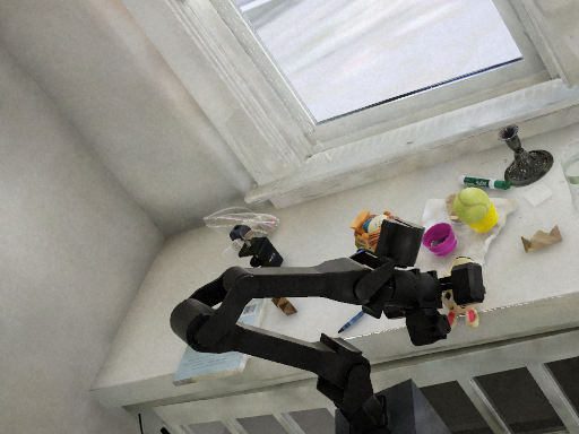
Q: Please tell me the depth of the magenta cup at (440,249) as seen from the camera. In metres, please. Leave out the unit.
A: 1.94
Q: Please tell me the depth of the black clamp at (255,245) as seen from the camera. In metres, please. Leave out the unit.
A: 2.21
Q: Please tell me the depth of the green white marker at (469,180) as seen from the camera. In metres, please. Leave out the unit.
A: 2.08
Q: Please tell me the depth of the green tennis ball at (471,208) as seen from the camera. In metres, please. Leave out the unit.
A: 1.90
